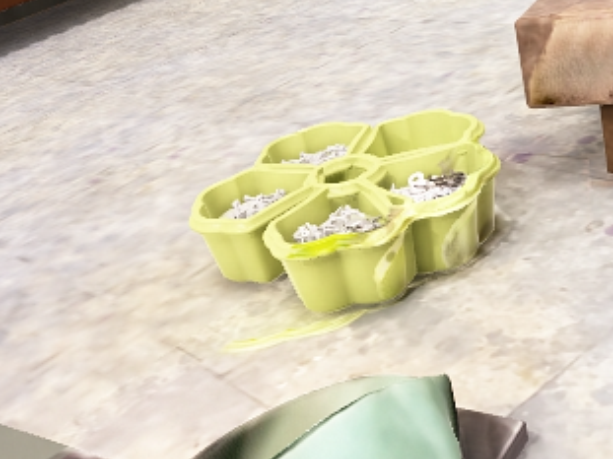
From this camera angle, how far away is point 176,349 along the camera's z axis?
0.609 metres

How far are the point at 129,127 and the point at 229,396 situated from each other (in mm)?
626

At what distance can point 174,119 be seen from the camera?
1.086 meters

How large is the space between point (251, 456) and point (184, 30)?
3.862 ft

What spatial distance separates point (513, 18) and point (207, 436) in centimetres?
76.5

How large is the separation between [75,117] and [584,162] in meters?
0.729

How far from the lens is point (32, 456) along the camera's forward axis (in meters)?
0.535

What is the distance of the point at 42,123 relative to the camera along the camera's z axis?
1.222 meters

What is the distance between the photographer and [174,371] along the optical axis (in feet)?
1.920

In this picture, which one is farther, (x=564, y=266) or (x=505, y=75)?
(x=505, y=75)

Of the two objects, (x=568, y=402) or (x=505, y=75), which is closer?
(x=568, y=402)

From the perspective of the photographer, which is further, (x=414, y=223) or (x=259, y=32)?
(x=259, y=32)

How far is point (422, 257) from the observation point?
23.58 inches

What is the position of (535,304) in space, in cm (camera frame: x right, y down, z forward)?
(13.9, 4.6, 54.6)

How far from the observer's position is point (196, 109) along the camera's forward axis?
1.100 metres

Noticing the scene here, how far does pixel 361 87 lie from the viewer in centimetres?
101.3

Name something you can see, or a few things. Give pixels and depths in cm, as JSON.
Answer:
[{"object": "lime green tray", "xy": [407, 243], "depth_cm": 58.6}]

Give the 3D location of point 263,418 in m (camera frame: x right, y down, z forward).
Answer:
(-0.022, 0.095, 0.453)
